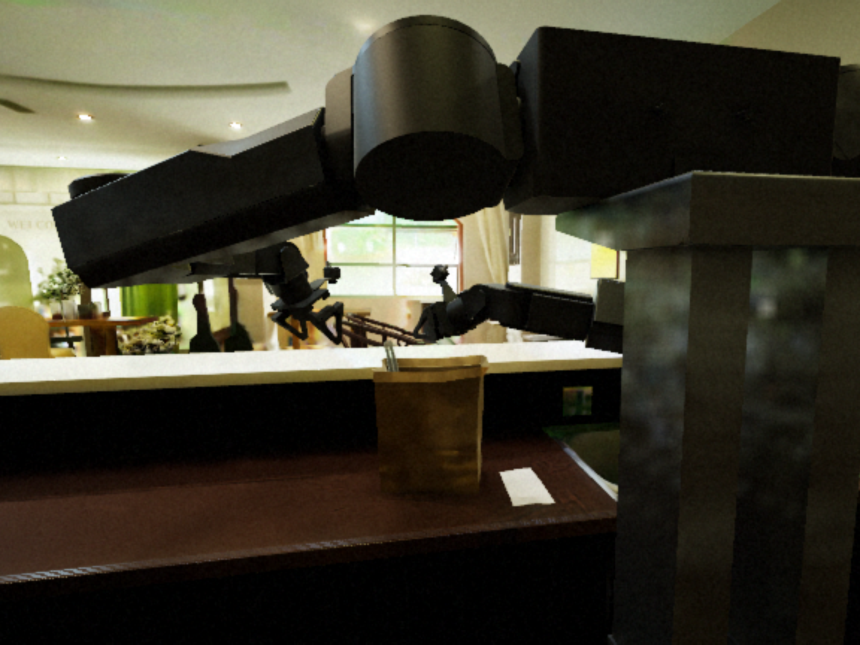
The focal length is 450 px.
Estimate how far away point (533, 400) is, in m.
1.33
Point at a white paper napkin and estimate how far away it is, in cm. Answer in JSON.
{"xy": [517, 483], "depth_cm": 97.2}
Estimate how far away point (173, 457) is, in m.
1.12
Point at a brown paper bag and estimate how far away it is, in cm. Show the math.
Position in the image: (423, 430)
Edge pixels: (430, 358), (430, 494)
Span in pixels = 494 - 358 = 136 px
True span ≈ 28.5 cm
Depth = focal length · true span / span in pixels = 450 · 28.5 / 136 = 94.3 cm
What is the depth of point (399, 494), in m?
0.93
